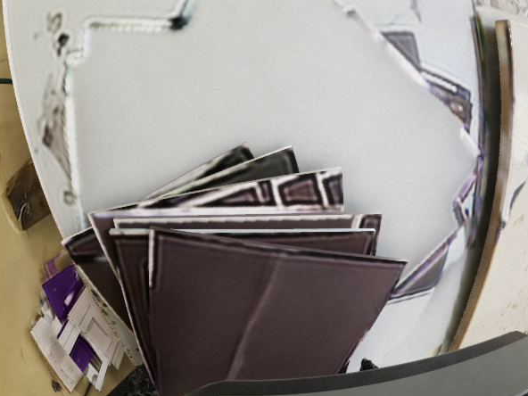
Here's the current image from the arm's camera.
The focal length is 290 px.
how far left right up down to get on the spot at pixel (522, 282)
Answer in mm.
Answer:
146 mm to the right; 33 mm up
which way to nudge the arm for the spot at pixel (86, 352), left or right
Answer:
Left
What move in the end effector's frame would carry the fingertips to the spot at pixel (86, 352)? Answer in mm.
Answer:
177 mm to the left; 129 mm down; 97 mm forward
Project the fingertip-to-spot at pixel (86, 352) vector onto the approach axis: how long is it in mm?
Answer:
About 97 mm
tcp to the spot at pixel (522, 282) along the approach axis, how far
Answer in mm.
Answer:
About 6 mm
